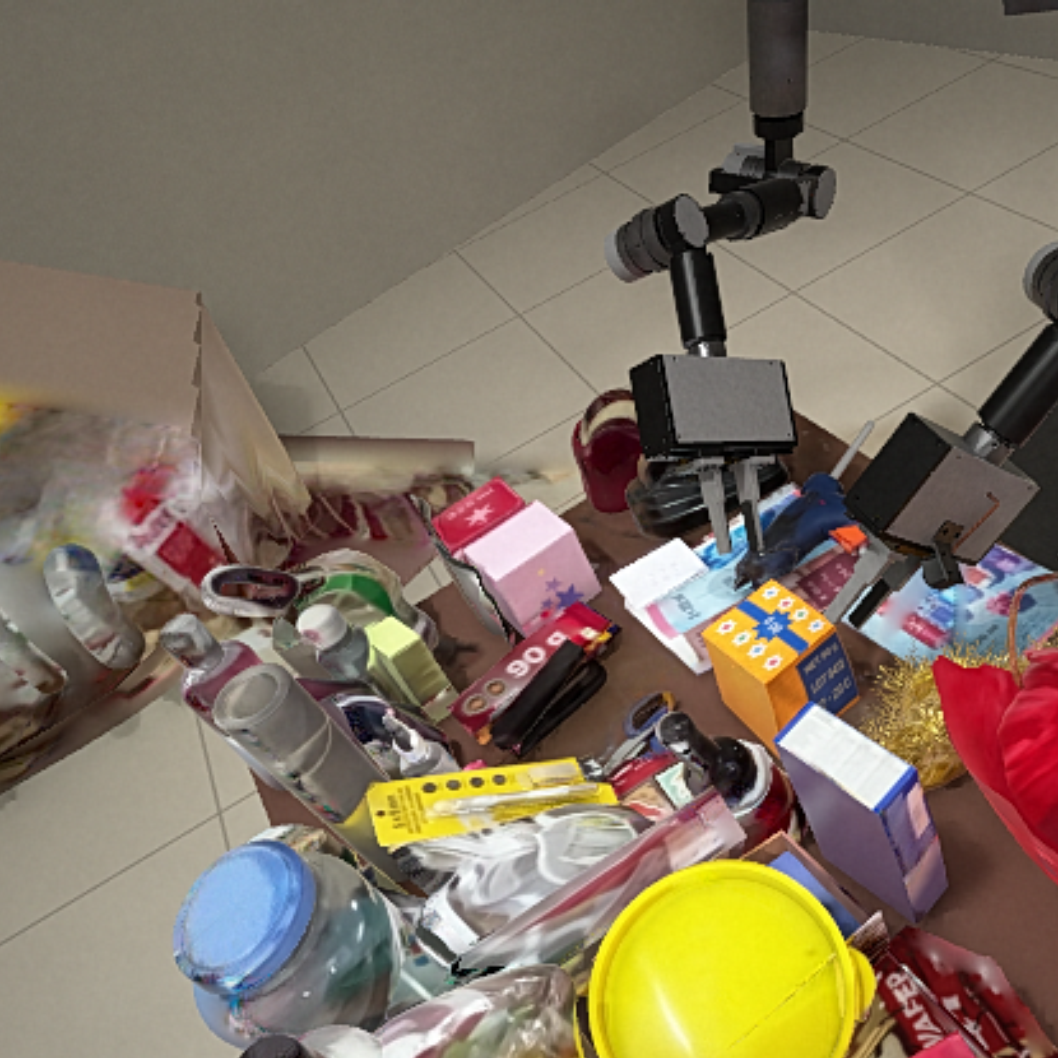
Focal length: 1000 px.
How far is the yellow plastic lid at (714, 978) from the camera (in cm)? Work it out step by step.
Physical span ≈ 17.7 cm
Edges: (602, 944), (853, 1021)
Span in the image = sqrt((853 - 602)^2 + (1021 - 944)^2) = 263 px
Depth = focal length * physical span / span in the image = 1000 * 17.7 / 263 = 67.3 cm
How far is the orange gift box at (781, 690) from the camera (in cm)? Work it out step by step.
Physical span ≈ 12.1 cm
Edges: (729, 706), (850, 670)
Span in the image = sqrt((850 - 729)^2 + (706 - 670)^2) = 126 px
Depth = focal length * physical span / span in the image = 1000 * 12.1 / 126 = 96.0 cm
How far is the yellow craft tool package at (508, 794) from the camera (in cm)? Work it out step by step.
Physical span ≈ 19.2 cm
Edges: (372, 816), (591, 782)
Span in the image = sqrt((591 - 372)^2 + (816 - 782)^2) = 222 px
Depth = focal length * physical span / span in the image = 1000 * 19.2 / 222 = 86.5 cm
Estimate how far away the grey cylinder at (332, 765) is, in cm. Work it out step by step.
Physical span ≈ 6.3 cm
Edges: (300, 800), (354, 742)
Span in the image = sqrt((354 - 300)^2 + (800 - 742)^2) = 79 px
Depth = focal length * physical span / span in the image = 1000 * 6.3 / 79 = 79.7 cm
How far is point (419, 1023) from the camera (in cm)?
63.2
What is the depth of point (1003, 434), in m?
0.73
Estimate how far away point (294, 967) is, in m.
0.69
